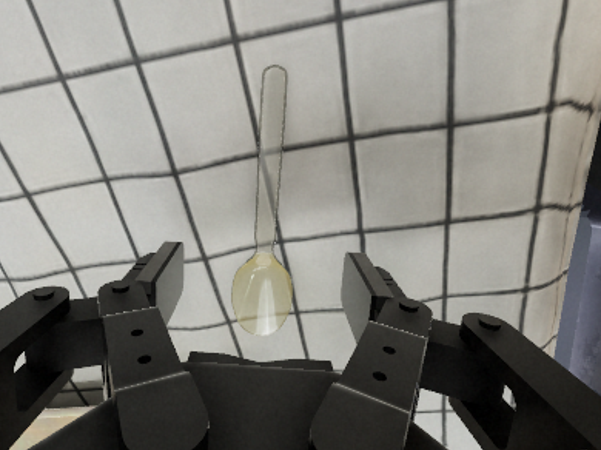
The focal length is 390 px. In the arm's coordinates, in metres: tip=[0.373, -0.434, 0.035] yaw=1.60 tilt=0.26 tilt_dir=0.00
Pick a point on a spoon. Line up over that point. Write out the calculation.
Spoon: at (256, 299)
Spot straight below the gripper: (264, 229)
Offset right in the picture ≈ -0.002 m
Offset up in the picture ≈ -0.044 m
Picture right, in the arm's axes = (cos(yaw), sin(yaw)) = (cos(1.60), sin(1.60)) = (-0.029, 1.000)
Picture up, in the arm's axes = (-sin(yaw), cos(yaw)) = (-1.000, -0.029)
Move = offset right · picture right + offset up · picture up = -0.002 · (-0.029, 1.000) + (-0.044) · (-1.000, -0.029) = (0.044, -0.001) m
Target = tip + move = (0.373, -0.434) + (0.044, -0.001) = (0.417, -0.435) m
Length of the move = √(0.044² + (-0.001)²) = 0.044 m
Lined up before moving (within 0.02 m)? 0.044 ≥ 0.02, so no
